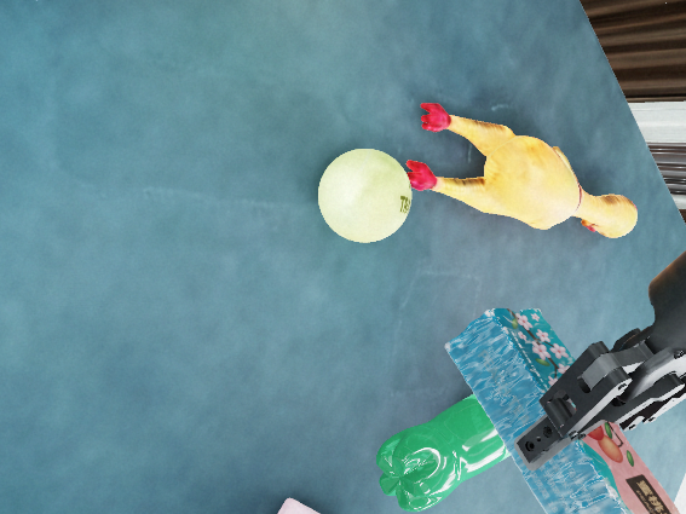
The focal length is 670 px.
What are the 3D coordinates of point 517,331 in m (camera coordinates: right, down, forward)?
(0.116, 0.050, 0.446)

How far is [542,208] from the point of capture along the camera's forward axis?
58.3 cm

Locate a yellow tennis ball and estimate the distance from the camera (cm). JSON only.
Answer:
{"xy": [361, 180], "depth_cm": 44.8}

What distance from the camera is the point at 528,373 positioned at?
42.2 centimetres

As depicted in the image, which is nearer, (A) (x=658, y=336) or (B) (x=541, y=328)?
(A) (x=658, y=336)

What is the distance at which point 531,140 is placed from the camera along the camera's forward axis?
0.570m

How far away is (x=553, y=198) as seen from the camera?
1.895ft

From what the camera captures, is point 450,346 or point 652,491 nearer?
point 652,491

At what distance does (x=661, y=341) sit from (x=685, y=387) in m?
0.053

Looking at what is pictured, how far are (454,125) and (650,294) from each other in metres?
0.240

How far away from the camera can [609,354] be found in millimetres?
344

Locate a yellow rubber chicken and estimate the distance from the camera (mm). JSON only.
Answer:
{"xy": [520, 178], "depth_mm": 560}

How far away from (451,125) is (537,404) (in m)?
0.244

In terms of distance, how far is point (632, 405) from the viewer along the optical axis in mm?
370

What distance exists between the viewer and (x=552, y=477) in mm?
402

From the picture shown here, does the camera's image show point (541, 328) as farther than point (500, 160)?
No

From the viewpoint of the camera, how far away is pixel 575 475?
15.39 inches

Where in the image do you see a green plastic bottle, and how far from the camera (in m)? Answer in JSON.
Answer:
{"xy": [463, 445], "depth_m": 0.555}

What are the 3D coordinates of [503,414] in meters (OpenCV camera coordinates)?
(0.104, 0.101, 0.432)

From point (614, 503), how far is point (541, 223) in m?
0.287
